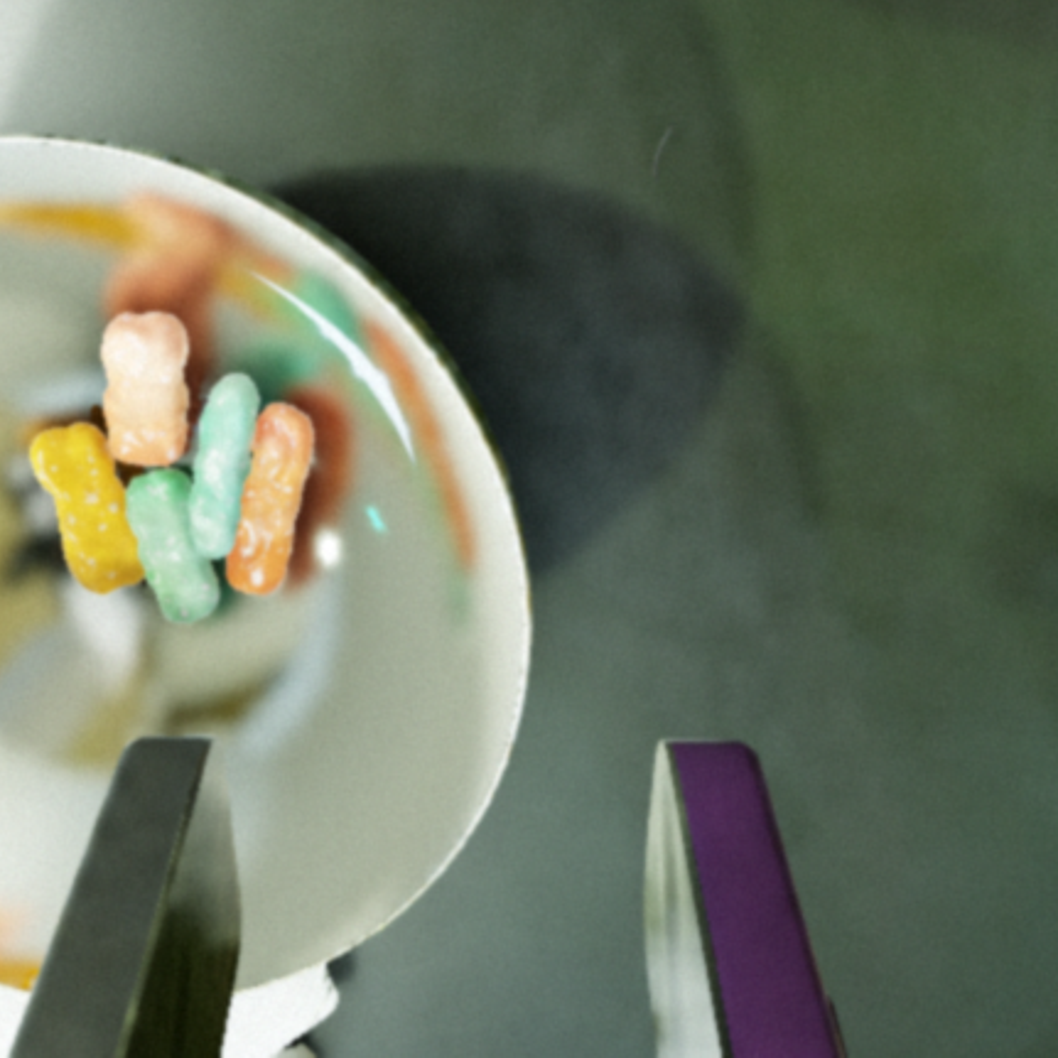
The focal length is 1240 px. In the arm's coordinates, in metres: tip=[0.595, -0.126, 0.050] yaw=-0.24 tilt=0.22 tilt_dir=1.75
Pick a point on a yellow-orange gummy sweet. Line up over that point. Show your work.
Yellow-orange gummy sweet: pixel (94, 519)
Going straight down, the gripper lands at: (508, 511)
Error right in the image ≈ -0.073 m
Error up in the image ≈ -0.016 m
Image right, in the arm's axes = (cos(yaw), sin(yaw)) = (cos(-0.24), sin(-0.24)) = (0.971, -0.238)
Image up, in the arm's axes = (-sin(yaw), cos(yaw)) = (0.238, 0.971)
Move = error right × image right + error up × image up = -0.073 × (0.971, -0.238) + (-0.016) × (0.238, 0.971) = (-0.075, 0.002) m
Target = tip + move = (0.595, -0.126) + (-0.075, 0.002) = (0.520, -0.124) m
Distance to move = √((-0.075)² + 0.002²) = 0.075 m
Lined up to begin with (within 0.02 m)? 0.075 ≥ 0.02, so no
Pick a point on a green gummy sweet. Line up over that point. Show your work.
Green gummy sweet: pixel (214, 506)
Going straight down, the gripper lands at: (508, 511)
Error right in the image ≈ -0.052 m
Error up in the image ≈ -0.013 m
Image right, in the arm's axes = (cos(yaw), sin(yaw)) = (cos(-0.24), sin(-0.24)) = (0.971, -0.238)
Image up, in the arm's axes = (-sin(yaw), cos(yaw)) = (0.238, 0.971)
Move = error right × image right + error up × image up = -0.052 × (0.971, -0.238) + (-0.013) × (0.238, 0.971) = (-0.054, 0.000) m
Target = tip + move = (0.595, -0.126) + (-0.054, 0.000) = (0.541, -0.126) m
Distance to move = √((-0.054)² + 0.000²) = 0.054 m
Lined up to begin with (within 0.02 m)? 0.054 ≥ 0.02, so no
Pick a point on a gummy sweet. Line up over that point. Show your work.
Gummy sweet: pixel (146, 416)
Going straight down, the gripper lands at: (508, 511)
Error right in the image ≈ -0.063 m
Error up in the image ≈ 0.003 m
Image right, in the arm's axes = (cos(yaw), sin(yaw)) = (cos(-0.24), sin(-0.24)) = (0.971, -0.238)
Image up, in the arm's axes = (-sin(yaw), cos(yaw)) = (0.238, 0.971)
Move = error right × image right + error up × image up = -0.063 × (0.971, -0.238) + 0.003 × (0.238, 0.971) = (-0.060, 0.018) m
Target = tip + move = (0.595, -0.126) + (-0.060, 0.018) = (0.535, -0.108) m
Distance to move = √((-0.060)² + 0.018²) = 0.063 m
Lined up to begin with (within 0.02 m)? 0.063 ≥ 0.02, so no
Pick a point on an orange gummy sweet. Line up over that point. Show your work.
Orange gummy sweet: pixel (263, 560)
Going straight down, the gripper lands at: (508, 511)
Error right in the image ≈ -0.044 m
Error up in the image ≈ -0.022 m
Image right, in the arm's axes = (cos(yaw), sin(yaw)) = (cos(-0.24), sin(-0.24)) = (0.971, -0.238)
Image up, in the arm's axes = (-sin(yaw), cos(yaw)) = (0.238, 0.971)
Move = error right × image right + error up × image up = -0.044 × (0.971, -0.238) + (-0.022) × (0.238, 0.971) = (-0.048, -0.011) m
Target = tip + move = (0.595, -0.126) + (-0.048, -0.011) = (0.547, -0.137) m
Distance to move = √((-0.048)² + (-0.011)²) = 0.049 m
Lined up to begin with (within 0.02 m)? 0.049 ≥ 0.02, so no
